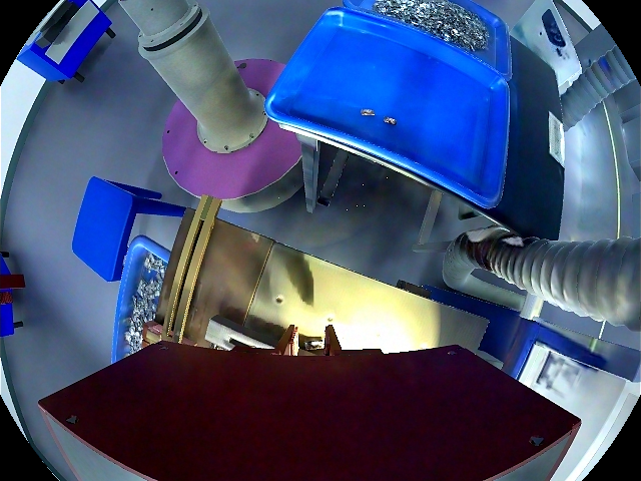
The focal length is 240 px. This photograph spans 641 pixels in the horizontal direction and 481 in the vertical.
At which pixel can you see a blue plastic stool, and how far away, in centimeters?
[99, 244], 53.7 centimeters

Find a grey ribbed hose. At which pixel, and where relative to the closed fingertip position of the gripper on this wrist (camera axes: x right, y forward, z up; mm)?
[582,271], offset (259, -57, 51)

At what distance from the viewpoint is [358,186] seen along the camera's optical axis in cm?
101.0

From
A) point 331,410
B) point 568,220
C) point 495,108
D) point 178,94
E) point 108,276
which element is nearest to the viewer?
point 331,410

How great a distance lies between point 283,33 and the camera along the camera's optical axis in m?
1.056

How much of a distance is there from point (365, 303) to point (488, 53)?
518mm

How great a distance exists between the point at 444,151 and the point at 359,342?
263 millimetres

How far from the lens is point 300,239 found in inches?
39.41

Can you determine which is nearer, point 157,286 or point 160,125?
point 157,286

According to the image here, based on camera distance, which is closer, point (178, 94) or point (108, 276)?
point (178, 94)

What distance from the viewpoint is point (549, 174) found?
28.9cm

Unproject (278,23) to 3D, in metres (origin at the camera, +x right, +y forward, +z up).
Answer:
(-0.253, 1.061, 1.318)

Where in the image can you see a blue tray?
[440, 103]

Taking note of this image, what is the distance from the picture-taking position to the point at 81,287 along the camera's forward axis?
993 mm

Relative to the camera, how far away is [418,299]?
21.7 centimetres

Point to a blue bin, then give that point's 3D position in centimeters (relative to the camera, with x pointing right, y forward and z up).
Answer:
(126,294), at (-28.4, 27.4, -7.9)

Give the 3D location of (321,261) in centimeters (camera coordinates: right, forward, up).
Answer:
(0.0, 21.9, -1.8)

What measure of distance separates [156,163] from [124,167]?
0.843 ft

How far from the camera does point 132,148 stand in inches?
40.48

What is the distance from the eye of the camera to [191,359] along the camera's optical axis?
0.090 m
